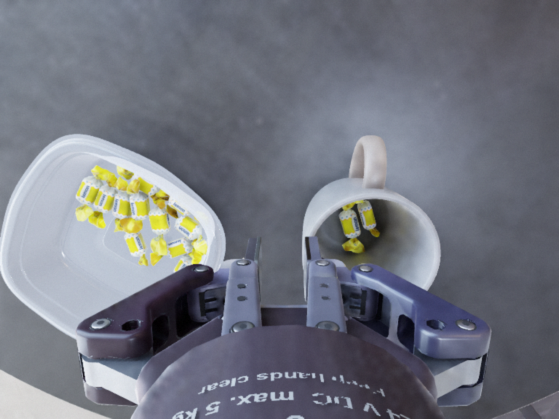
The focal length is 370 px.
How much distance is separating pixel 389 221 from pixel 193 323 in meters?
0.220

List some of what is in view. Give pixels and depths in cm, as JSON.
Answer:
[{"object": "sweet", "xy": [140, 249], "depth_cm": 34.0}]

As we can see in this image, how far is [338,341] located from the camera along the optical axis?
2.83 inches

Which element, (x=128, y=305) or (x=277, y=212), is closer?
(x=128, y=305)

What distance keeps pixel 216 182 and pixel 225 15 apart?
0.460 ft

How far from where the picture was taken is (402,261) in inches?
11.25

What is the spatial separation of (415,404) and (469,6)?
33.3cm

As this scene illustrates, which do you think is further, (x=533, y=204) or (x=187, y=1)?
(x=533, y=204)

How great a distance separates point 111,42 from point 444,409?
0.482 meters

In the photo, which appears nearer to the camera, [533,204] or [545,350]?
[533,204]

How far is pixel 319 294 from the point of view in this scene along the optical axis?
128 millimetres

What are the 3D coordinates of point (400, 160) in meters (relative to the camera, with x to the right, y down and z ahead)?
(0.109, -0.044, 0.330)

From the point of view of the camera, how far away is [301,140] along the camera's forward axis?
1.073 ft

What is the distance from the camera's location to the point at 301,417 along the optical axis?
0.172ft

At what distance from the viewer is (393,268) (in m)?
0.292

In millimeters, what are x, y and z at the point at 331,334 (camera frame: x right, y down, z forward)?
(10, 25, 74)

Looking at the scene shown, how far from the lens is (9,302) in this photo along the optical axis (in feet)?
1.221

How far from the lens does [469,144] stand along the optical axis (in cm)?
32.5
